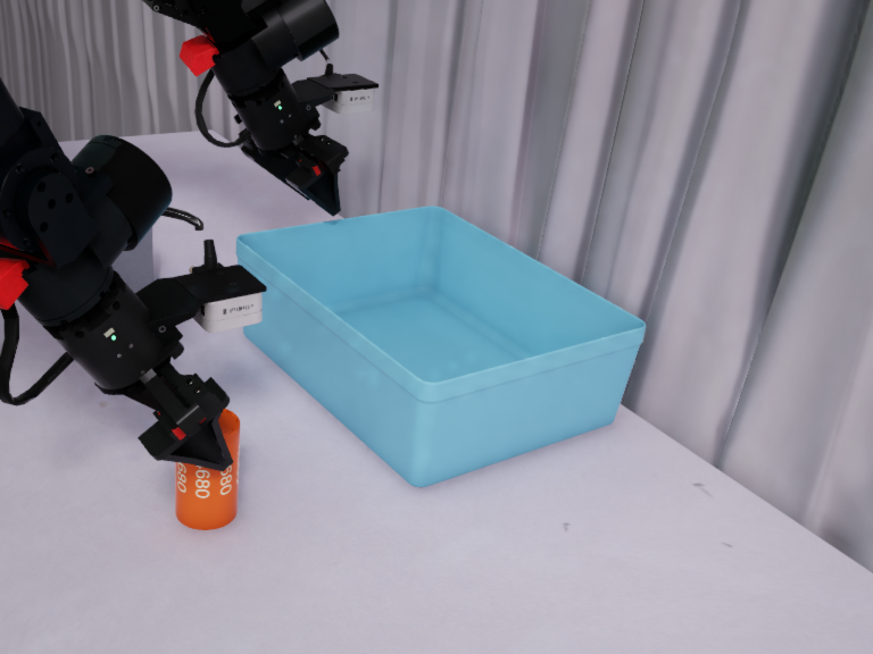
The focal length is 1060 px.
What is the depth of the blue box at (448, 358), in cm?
103.3
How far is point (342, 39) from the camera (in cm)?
132.6
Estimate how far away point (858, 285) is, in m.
0.793
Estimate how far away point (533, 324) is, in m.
1.069
